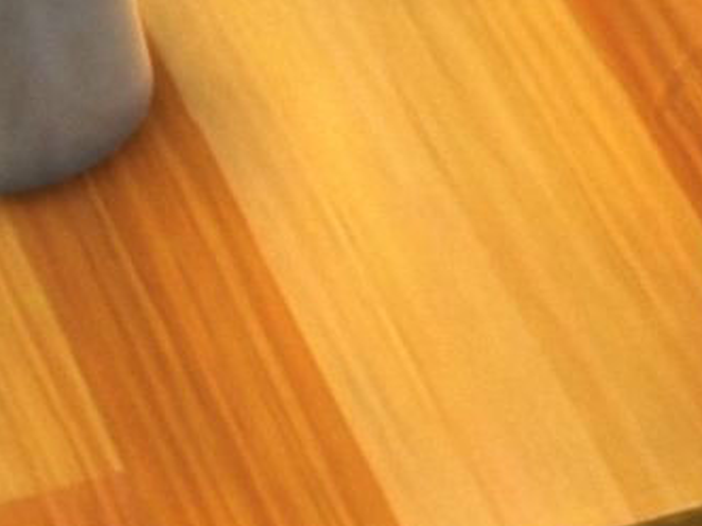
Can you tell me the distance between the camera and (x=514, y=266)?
2.548 feet

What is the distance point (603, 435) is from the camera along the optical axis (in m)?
0.747

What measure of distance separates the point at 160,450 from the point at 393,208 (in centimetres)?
5.9

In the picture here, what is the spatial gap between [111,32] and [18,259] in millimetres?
36

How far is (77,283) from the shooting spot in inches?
30.69

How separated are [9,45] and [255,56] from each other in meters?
0.050

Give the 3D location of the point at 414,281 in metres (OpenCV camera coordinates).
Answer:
(0.009, 0.003, 0.775)

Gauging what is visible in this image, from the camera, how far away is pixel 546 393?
75.5 centimetres

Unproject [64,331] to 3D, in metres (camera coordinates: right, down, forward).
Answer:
(-0.040, 0.010, 0.771)

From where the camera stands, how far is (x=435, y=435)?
29.51 inches

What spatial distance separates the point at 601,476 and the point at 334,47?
0.342ft

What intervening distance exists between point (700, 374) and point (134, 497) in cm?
7.9

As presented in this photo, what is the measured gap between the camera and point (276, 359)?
764 millimetres

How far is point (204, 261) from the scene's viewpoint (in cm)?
78.2

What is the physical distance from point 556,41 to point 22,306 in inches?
3.71

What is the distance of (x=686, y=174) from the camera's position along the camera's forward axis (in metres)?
0.790

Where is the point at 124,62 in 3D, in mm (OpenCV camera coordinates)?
(-33, -29, 799)

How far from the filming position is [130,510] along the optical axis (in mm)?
742
